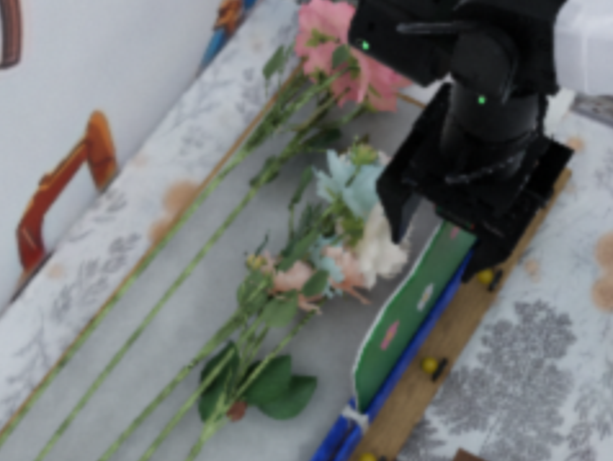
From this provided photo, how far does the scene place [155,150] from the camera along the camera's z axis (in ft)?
3.261

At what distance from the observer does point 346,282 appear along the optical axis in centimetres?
84.2

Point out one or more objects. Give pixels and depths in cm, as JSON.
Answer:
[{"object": "light blue flower sprig", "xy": [343, 189], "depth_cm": 81.4}, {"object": "wavy-topped panel", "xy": [433, 274], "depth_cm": 80.5}, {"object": "peach flower sprig", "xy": [274, 392], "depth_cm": 80.8}, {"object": "tall pink flower sprig", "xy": [266, 173], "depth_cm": 88.3}]

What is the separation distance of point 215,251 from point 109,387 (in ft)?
0.504

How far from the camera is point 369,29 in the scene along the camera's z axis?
0.638 m

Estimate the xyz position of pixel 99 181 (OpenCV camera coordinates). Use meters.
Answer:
(-0.202, -0.048, 0.982)

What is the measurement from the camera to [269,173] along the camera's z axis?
2.900ft

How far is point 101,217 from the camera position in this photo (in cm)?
95.9

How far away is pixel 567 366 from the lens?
84.4 centimetres

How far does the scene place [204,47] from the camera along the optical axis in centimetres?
104.1

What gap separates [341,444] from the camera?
81.4 cm

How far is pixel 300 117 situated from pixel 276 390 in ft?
0.967

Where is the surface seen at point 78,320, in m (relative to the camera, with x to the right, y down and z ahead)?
(-0.205, 0.081, 0.905)
